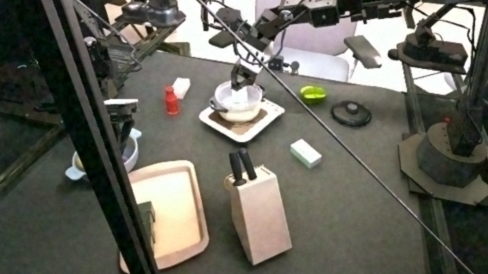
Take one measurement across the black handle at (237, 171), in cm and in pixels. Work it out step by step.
Real span ≈ 5.8 cm
Endpoints: (235, 150), (240, 186)
Span in pixels = √((240 - 235)² + (186 - 150)²) = 36 px
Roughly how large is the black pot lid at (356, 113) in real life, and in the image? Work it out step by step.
Real span ≈ 11.3 cm
Endpoints: (330, 113), (371, 113)
Span in pixels = 371 - 330 = 41 px
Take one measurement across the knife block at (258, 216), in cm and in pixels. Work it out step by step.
Real span ≈ 14.0 cm
Endpoints: (250, 181), (268, 259)
Span in pixels = √((268 - 250)² + (259 - 181)²) = 80 px
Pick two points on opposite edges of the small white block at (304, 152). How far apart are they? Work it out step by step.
Real span ≈ 7.3 cm
Endpoints: (294, 143), (317, 163)
Span in pixels = √((317 - 294)² + (163 - 143)²) = 30 px
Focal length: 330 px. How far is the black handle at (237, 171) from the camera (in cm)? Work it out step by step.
Distance = focal length × real span / span in pixels = 330 × 5.8 / 36 = 53.2 cm
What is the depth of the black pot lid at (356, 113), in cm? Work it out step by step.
Distance = focal length × real span / span in pixels = 330 × 11.3 / 41 = 91.0 cm
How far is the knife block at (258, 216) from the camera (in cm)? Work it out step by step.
Distance = focal length × real span / span in pixels = 330 × 14.0 / 80 = 57.8 cm
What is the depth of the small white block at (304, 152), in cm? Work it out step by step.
Distance = focal length × real span / span in pixels = 330 × 7.3 / 30 = 80.3 cm
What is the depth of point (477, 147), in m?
0.712
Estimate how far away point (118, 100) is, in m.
0.676
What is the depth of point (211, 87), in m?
0.981
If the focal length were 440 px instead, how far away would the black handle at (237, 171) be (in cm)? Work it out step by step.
Distance = focal length × real span / span in pixels = 440 × 5.8 / 36 = 70.9 cm
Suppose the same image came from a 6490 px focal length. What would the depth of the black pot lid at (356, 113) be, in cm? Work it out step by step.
Distance = focal length × real span / span in pixels = 6490 × 11.3 / 41 = 1788.7 cm
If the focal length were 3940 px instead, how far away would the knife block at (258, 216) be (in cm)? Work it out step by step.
Distance = focal length × real span / span in pixels = 3940 × 14.0 / 80 = 689.5 cm
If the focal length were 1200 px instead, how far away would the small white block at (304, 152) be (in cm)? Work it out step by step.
Distance = focal length × real span / span in pixels = 1200 × 7.3 / 30 = 292.0 cm
